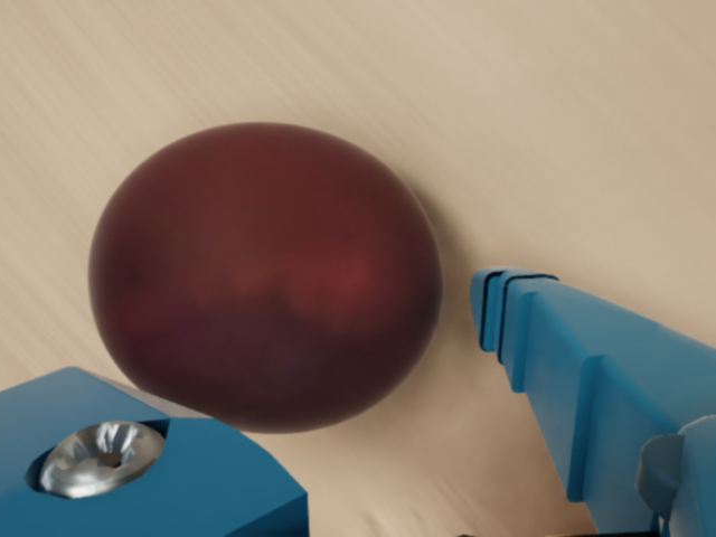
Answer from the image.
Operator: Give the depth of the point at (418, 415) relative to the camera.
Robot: The camera is 0.136 metres from the point at (418, 415).
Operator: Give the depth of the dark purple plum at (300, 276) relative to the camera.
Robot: The camera is 0.084 metres from the dark purple plum at (300, 276).
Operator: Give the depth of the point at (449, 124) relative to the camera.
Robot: The camera is 0.116 metres from the point at (449, 124).
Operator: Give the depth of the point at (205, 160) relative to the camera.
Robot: The camera is 0.089 metres from the point at (205, 160).
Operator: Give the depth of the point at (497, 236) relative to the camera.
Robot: The camera is 0.118 metres from the point at (497, 236).
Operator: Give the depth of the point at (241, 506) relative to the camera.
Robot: The camera is 0.024 metres from the point at (241, 506).
